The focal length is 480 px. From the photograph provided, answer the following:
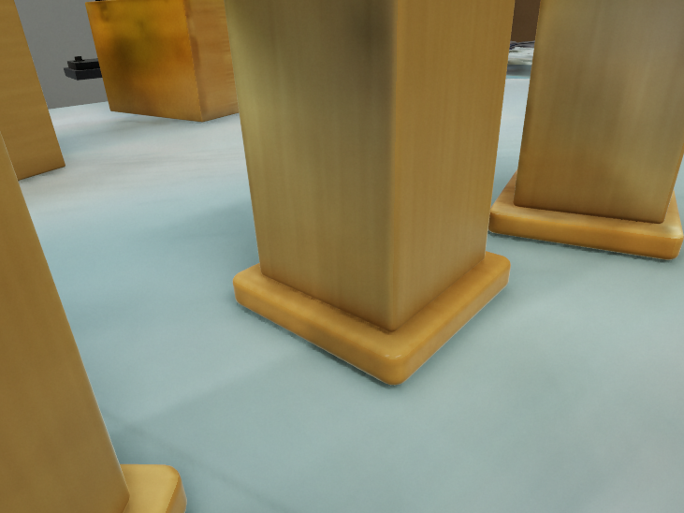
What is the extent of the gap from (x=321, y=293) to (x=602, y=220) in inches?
3.71

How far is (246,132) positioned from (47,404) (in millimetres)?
71

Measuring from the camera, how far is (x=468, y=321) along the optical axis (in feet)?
0.376

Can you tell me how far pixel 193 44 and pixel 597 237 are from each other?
29.5cm

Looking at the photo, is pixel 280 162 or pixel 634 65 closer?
pixel 280 162

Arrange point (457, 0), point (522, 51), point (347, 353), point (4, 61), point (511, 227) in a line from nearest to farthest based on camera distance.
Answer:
point (457, 0), point (347, 353), point (511, 227), point (4, 61), point (522, 51)

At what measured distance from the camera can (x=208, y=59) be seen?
0.343 metres

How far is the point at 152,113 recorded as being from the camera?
0.379 m

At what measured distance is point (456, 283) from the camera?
0.116 m

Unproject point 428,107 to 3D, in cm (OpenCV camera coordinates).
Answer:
(1.5, -2.6, 8.4)

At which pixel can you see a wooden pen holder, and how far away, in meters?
(564, 229), 0.148 meters

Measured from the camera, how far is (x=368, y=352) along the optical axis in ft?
0.317

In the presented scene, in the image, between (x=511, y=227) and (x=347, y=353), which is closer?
(x=347, y=353)

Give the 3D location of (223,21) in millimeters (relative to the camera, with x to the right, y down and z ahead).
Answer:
(-87, -171, 346)

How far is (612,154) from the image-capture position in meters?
0.139

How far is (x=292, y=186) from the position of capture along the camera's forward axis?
0.101 m

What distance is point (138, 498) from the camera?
0.221ft
